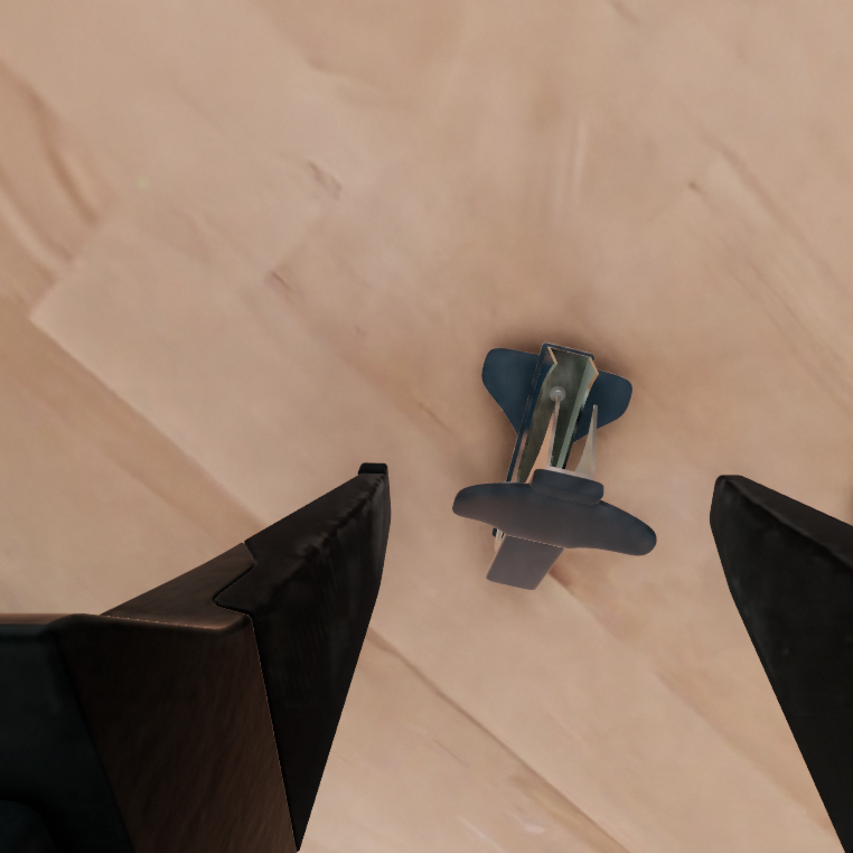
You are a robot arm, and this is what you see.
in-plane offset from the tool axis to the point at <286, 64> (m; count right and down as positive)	[-0.055, -0.078]
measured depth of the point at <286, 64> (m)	0.129
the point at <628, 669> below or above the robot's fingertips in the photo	below
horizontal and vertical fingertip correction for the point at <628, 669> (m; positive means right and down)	[0.027, 0.071]
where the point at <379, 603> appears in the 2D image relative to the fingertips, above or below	below
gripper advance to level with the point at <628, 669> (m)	0.029
